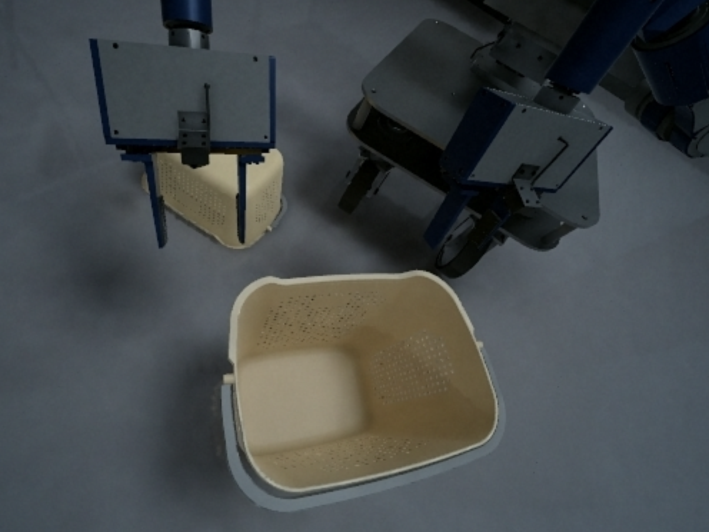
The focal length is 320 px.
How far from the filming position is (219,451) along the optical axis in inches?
21.91

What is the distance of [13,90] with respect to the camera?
2.247ft

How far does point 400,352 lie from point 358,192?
15.35 inches

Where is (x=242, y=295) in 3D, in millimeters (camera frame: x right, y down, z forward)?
(-138, 33, 367)

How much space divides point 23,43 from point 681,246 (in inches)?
97.35

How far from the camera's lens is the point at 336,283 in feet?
1.496

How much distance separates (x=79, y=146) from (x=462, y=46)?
102.2 cm

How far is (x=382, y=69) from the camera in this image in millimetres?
669

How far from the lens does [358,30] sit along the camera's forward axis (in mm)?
1530

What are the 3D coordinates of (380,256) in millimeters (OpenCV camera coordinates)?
(55, -31, 913)

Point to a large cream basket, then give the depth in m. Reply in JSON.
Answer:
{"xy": [295, 411], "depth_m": 0.638}

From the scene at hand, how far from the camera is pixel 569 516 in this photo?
0.783 meters

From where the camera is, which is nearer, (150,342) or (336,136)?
(150,342)

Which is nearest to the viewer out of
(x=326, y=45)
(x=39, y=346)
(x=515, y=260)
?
(x=39, y=346)

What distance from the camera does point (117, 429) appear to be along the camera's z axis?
0.504 metres

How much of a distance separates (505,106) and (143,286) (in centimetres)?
68.3

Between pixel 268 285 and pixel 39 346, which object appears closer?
pixel 268 285

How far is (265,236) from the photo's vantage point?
31.23 inches
